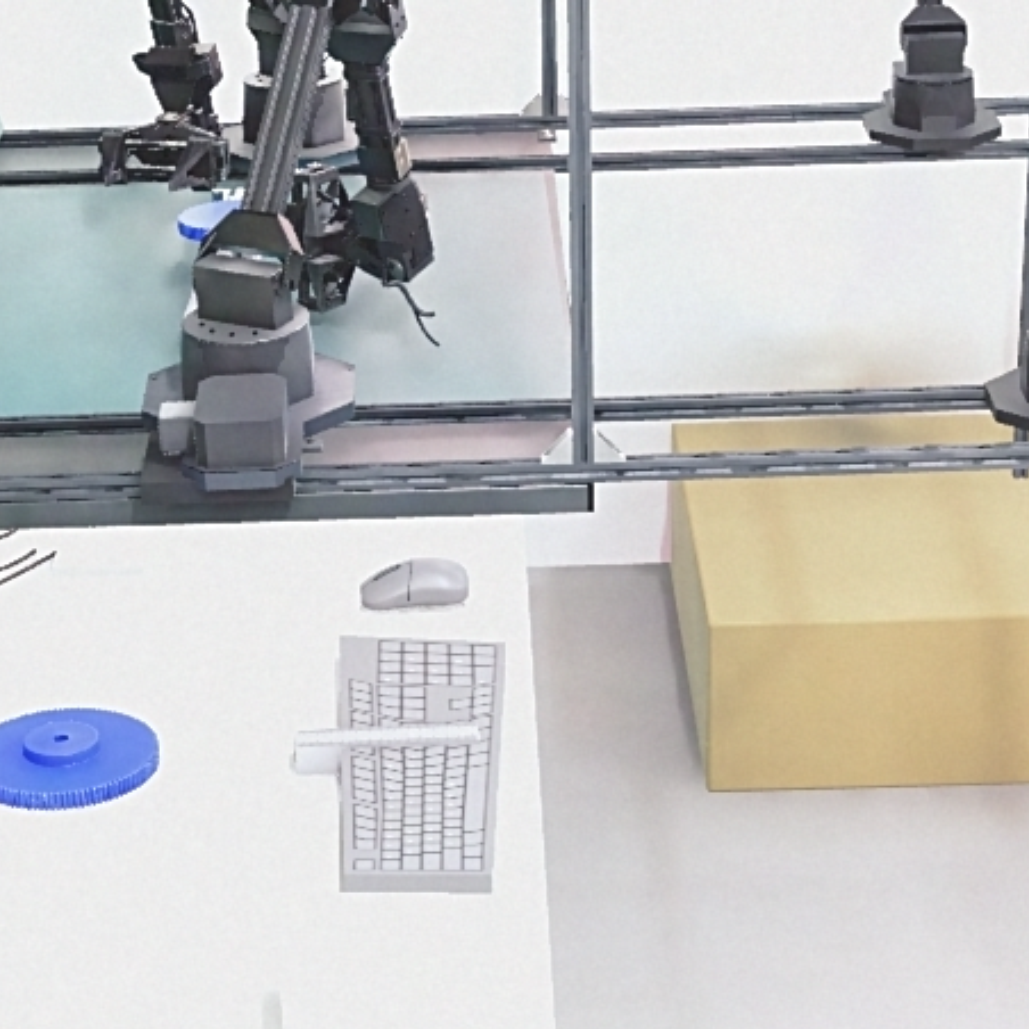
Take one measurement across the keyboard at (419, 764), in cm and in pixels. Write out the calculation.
Actual size ≈ 12.2 cm
Edge pixels: (341, 764), (500, 764)
Apparent size = 500 − 341 = 159 px
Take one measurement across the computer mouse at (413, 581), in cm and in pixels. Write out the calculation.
Actual size ≈ 9.6 cm
Edge pixels: (359, 586), (468, 577)
Apparent size = √((468 − 359)² + (586 − 577)²) = 109 px
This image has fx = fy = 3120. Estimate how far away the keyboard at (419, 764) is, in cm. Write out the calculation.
Distance from the camera = focal length × actual size ÷ apparent size = 3120 × 12.2 ÷ 159 = 239.4 cm
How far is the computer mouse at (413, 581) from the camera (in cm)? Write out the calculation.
Distance from the camera = focal length × actual size ÷ apparent size = 3120 × 9.6 ÷ 109 = 274.8 cm
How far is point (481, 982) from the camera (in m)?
2.04
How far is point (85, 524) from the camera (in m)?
2.93
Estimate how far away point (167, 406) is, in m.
2.91
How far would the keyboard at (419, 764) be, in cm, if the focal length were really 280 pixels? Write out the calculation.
Distance from the camera = focal length × actual size ÷ apparent size = 280 × 12.2 ÷ 159 = 21.5 cm
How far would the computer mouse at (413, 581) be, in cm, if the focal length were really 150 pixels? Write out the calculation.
Distance from the camera = focal length × actual size ÷ apparent size = 150 × 9.6 ÷ 109 = 13.2 cm
